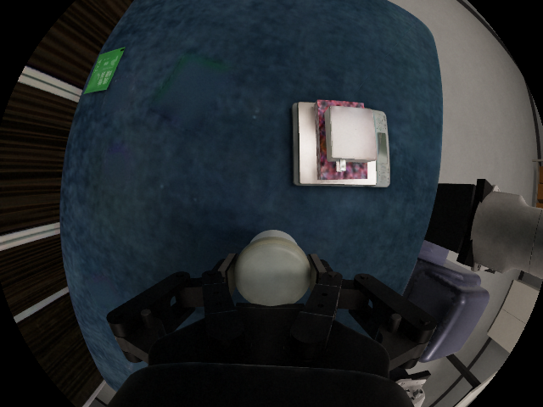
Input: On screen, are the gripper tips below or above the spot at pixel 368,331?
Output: Above.
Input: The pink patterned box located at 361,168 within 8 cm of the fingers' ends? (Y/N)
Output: N.
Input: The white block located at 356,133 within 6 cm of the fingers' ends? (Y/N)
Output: N.
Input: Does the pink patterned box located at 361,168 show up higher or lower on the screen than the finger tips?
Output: Higher.
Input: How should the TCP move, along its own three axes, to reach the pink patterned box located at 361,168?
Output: Right 9.7 cm / up 8.4 cm / forward 6.1 cm.
